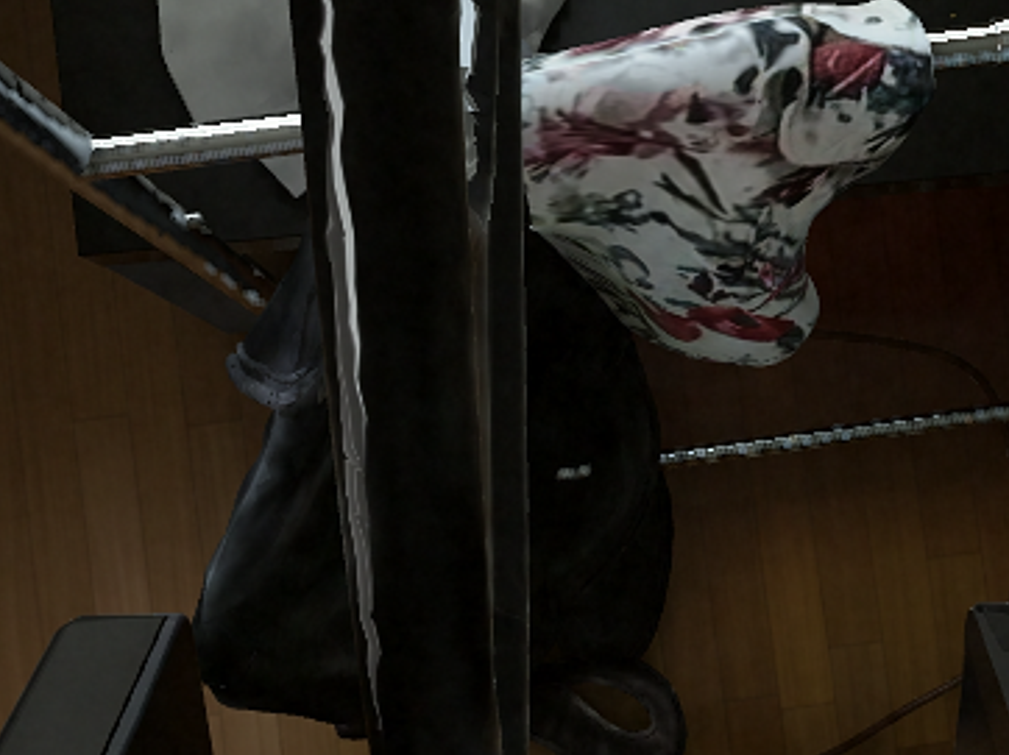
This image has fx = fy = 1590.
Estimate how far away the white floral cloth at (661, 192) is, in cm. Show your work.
Real size ≈ 15.8 cm
Opposite edges: (529, 202), (866, 178)
Size in pixels = √((866 - 529)² + (202 - 178)²) = 338 px
Distance from the camera = focal length × real size / size in pixels = 1590 × 15.8 / 338 = 74.3 cm
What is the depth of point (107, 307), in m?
1.520
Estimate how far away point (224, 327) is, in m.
1.475
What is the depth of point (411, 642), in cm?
7.0
